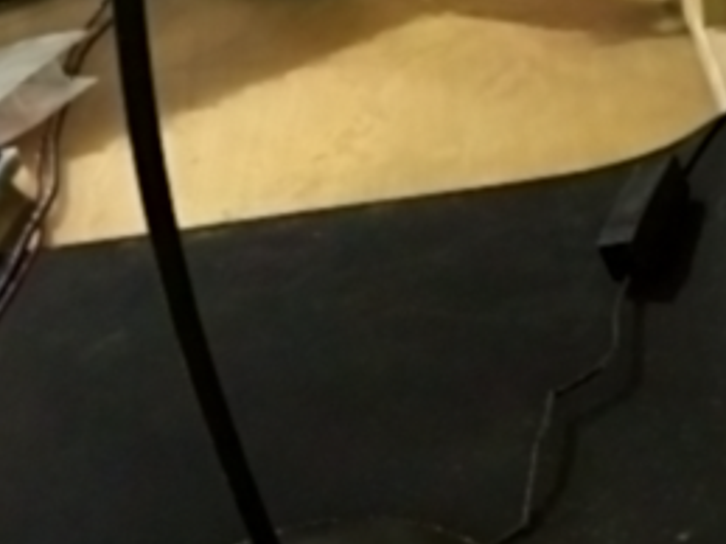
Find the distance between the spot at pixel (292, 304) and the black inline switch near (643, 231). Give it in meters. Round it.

0.14

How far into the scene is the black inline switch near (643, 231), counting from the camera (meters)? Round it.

0.48

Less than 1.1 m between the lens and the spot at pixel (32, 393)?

yes

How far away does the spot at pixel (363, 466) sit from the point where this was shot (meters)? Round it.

0.43

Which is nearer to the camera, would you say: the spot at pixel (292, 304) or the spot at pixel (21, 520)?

spot at pixel (21, 520)

